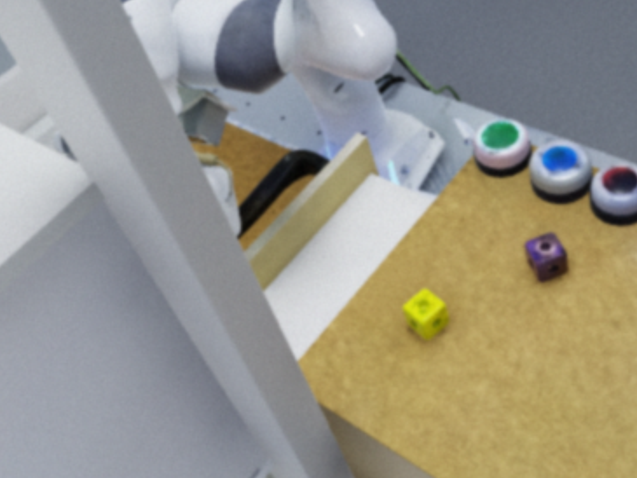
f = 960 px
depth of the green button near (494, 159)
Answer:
The green button near (494, 159) sits about 1093 millimeters away.
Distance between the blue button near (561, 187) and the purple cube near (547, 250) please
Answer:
Somewhere around 88 millimeters.
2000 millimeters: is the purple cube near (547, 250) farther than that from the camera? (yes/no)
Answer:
no
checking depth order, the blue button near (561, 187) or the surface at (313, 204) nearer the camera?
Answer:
The blue button near (561, 187) is closer.
